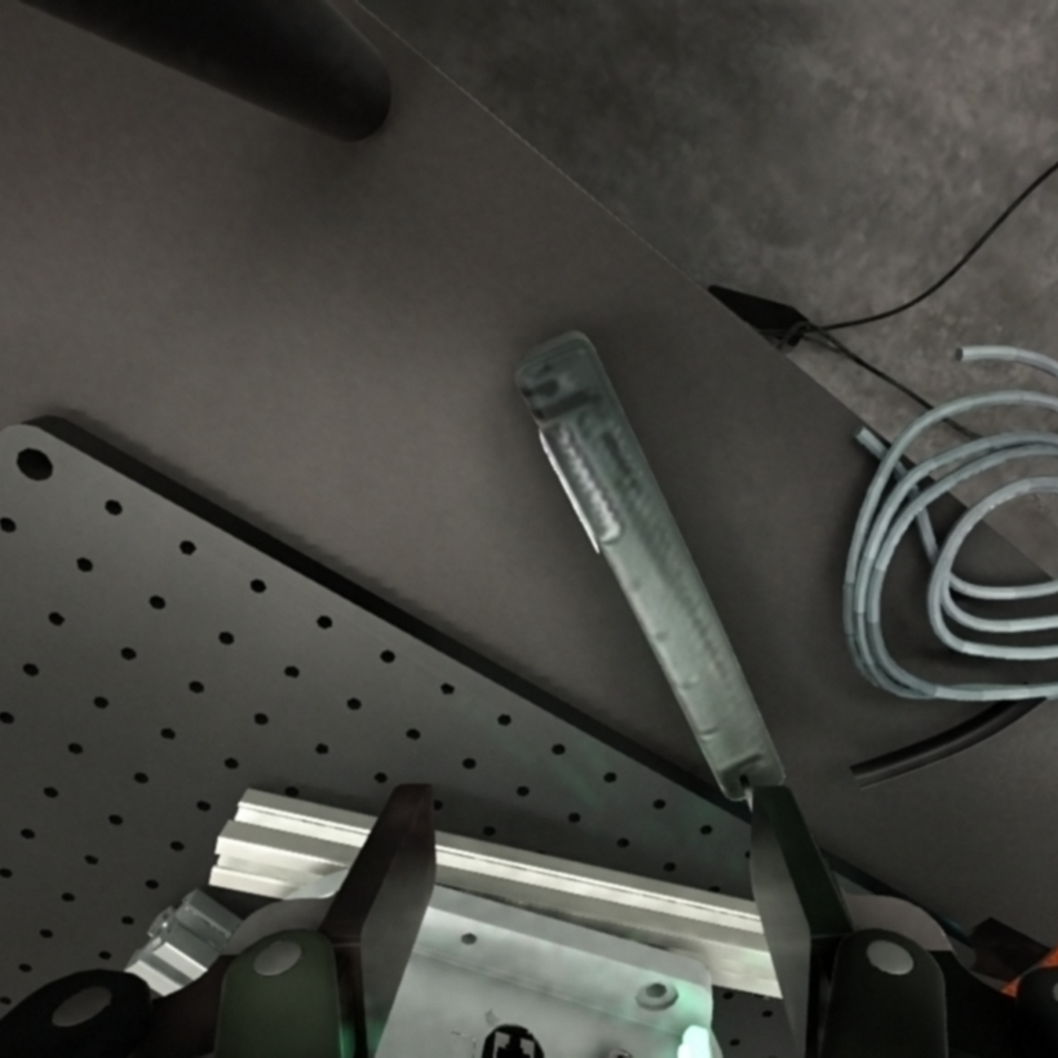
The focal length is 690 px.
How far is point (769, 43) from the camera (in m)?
0.832
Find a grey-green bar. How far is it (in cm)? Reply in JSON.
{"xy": [566, 391], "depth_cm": 19.4}
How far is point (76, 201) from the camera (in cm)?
20.4
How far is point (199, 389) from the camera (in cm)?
22.6
